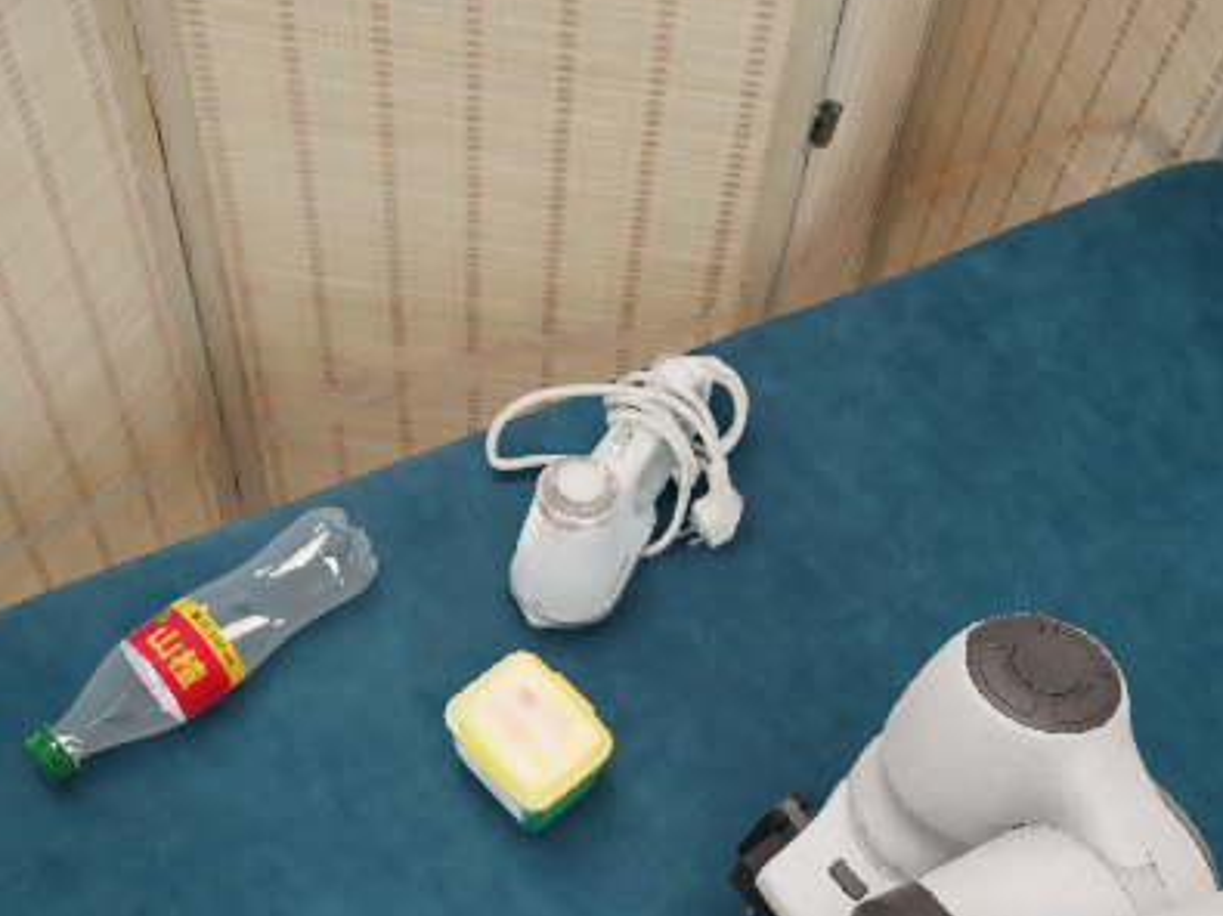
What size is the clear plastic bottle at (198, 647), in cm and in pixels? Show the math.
Physical size: about 22.4 cm
Edges: (55, 750), (362, 531)
Apparent size = sqrt((362 - 55)^2 + (750 - 531)^2) = 377 px
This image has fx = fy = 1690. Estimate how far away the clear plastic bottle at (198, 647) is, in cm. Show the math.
Depth = focal length * physical size / apparent size = 1690 * 22.4 / 377 = 100.4 cm
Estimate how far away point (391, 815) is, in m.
1.041
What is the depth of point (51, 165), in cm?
117.6
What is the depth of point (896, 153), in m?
1.871
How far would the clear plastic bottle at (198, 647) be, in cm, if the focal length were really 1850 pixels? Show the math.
Depth = focal length * physical size / apparent size = 1850 * 22.4 / 377 = 109.9 cm
